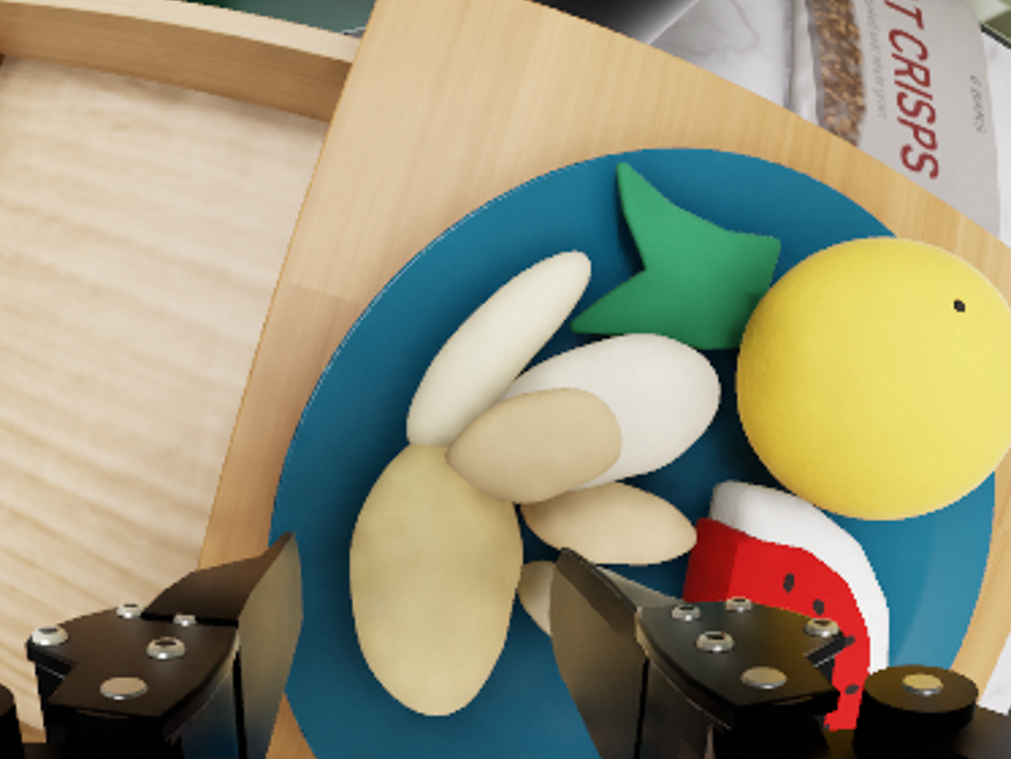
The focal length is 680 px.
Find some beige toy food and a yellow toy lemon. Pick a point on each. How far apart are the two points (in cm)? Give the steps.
Beige toy food: pixel (459, 464), depth ≈ 15.9 cm
Yellow toy lemon: pixel (898, 359), depth ≈ 12.7 cm
Gap across the image ≈ 10.3 cm
Depth gap = 15.9 − 12.7 = 3.2 cm
Straight-line distance = √(gap across the image² + depth gap²) = √(10.3² + 3.2²) = 10.8 cm
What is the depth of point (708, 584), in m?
0.17
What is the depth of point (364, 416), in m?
0.18
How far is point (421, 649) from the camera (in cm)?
15.4
